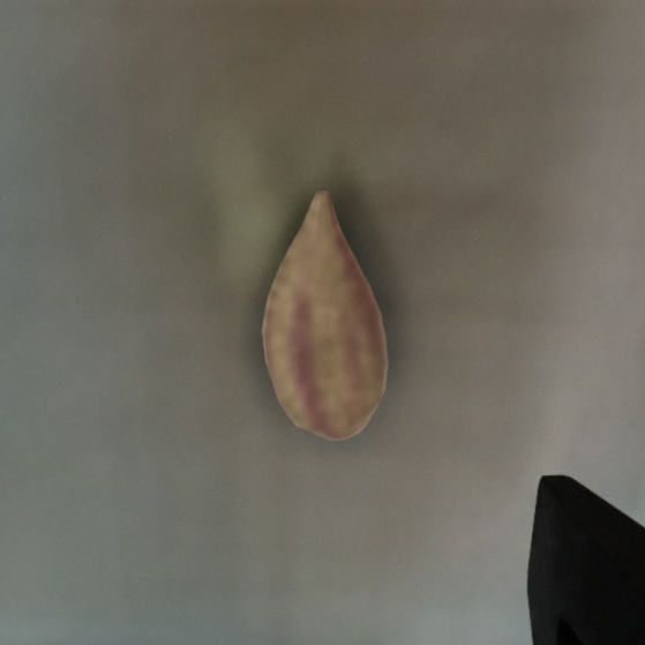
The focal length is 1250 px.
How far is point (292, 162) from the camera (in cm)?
16.0
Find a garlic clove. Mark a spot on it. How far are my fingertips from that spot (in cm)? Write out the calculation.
Where the fingertips would meet: at (256, 527), depth ≈ 12.5 cm
Garlic clove: at (335, 345), depth ≈ 16.0 cm
Forward = object depth - fingertip depth = 16.0 - 12.5 = 3.5 cm
Right of the fingertips ≈ 0.8 cm
Down from the fingertips ≈ -2.1 cm
Straight-line distance = √(forward² + right² + down²) = √(3.5² + 0.8² + (-2.1)²) = 4.2 cm
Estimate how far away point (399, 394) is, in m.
0.181
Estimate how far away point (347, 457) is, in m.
0.188
